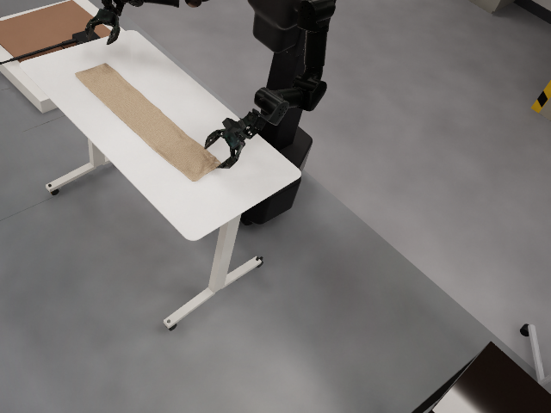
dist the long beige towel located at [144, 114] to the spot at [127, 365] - 1.10 meters
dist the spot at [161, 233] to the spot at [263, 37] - 1.16 meters
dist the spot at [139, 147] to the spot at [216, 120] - 0.37 meters
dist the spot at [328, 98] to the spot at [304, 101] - 1.78 meters
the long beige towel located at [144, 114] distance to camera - 2.22 meters
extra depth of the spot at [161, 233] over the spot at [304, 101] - 0.68 meters
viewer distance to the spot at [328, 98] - 3.84 meters
